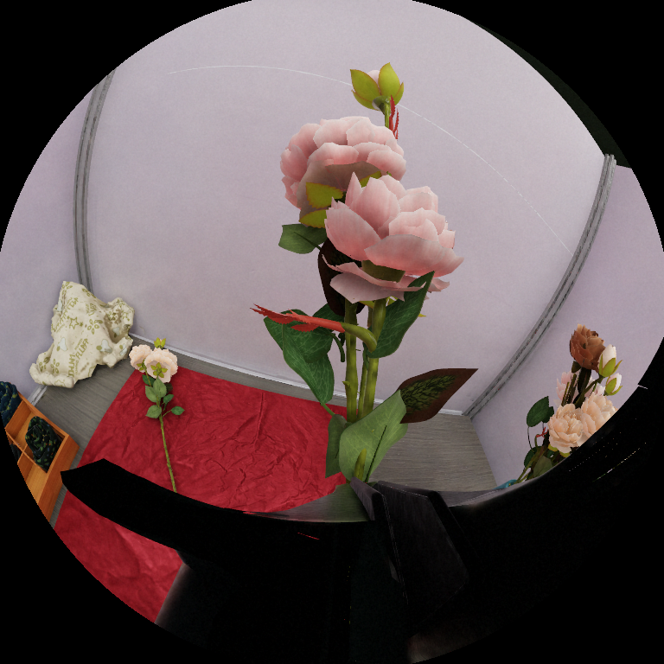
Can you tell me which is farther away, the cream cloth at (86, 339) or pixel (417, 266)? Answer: The cream cloth at (86, 339).
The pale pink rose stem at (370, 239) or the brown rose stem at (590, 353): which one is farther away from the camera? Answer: The brown rose stem.
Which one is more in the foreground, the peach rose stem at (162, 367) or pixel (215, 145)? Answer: Pixel (215, 145).
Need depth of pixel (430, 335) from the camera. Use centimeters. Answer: 49.1 centimeters.
